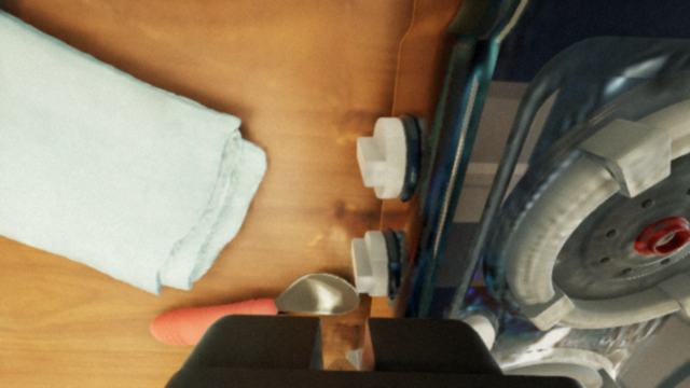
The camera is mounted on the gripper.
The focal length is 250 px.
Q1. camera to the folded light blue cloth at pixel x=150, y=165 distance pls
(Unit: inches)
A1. about 4.1 inches

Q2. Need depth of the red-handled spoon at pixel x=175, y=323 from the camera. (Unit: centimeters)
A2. about 14.7 centimeters

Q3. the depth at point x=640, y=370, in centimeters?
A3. about 11.8 centimeters

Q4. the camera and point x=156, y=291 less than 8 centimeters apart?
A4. no

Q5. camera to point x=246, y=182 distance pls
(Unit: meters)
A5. about 0.116 meters

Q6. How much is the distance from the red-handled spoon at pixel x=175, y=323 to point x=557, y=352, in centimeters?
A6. about 19.5 centimeters

